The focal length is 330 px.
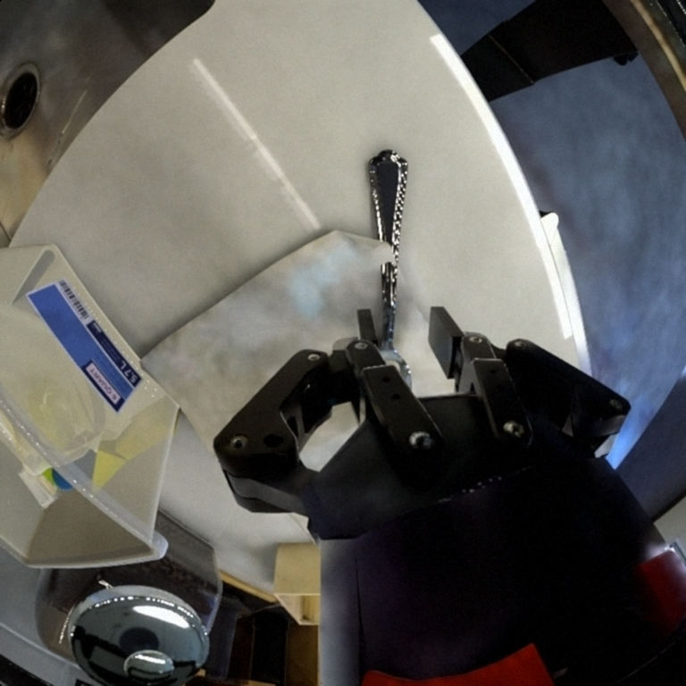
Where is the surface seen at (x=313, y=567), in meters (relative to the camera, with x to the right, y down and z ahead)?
(-0.030, 0.228, 0.284)

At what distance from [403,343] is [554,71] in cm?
47.9

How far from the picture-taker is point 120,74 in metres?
0.226

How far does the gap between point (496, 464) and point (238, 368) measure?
0.552ft

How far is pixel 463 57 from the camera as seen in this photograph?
1.398 feet

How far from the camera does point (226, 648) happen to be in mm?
282

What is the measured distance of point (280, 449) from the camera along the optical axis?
81mm

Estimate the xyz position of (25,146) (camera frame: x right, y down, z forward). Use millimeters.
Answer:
(-424, -262, 241)

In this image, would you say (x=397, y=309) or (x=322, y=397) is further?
(x=397, y=309)

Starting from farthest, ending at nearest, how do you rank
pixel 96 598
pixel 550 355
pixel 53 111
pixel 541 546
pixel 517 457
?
1. pixel 53 111
2. pixel 96 598
3. pixel 550 355
4. pixel 517 457
5. pixel 541 546

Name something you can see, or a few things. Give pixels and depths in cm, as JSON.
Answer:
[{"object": "silver spoon", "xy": [387, 163], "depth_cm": 15.2}]

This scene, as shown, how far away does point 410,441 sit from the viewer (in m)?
0.076

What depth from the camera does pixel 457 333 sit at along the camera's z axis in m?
0.138

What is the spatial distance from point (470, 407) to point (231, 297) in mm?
138

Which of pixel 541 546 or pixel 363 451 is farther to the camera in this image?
pixel 363 451

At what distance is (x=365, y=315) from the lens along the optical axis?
158 mm

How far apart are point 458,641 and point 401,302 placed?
17.2 cm

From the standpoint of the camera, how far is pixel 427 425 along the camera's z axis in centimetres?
8.0
